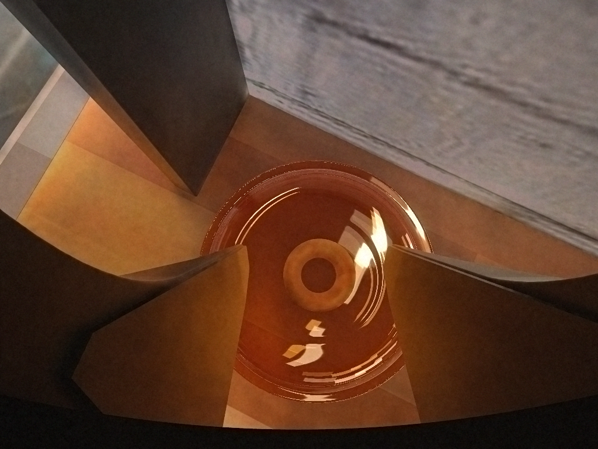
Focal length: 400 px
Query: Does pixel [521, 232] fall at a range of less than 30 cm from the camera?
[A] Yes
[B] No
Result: [A] Yes
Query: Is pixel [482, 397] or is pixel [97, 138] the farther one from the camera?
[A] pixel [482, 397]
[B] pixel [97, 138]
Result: [B] pixel [97, 138]
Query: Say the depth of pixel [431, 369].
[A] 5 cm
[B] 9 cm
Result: [B] 9 cm
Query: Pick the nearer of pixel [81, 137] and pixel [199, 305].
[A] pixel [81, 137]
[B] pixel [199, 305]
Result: [B] pixel [199, 305]
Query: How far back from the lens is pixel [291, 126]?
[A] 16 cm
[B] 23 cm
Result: [A] 16 cm
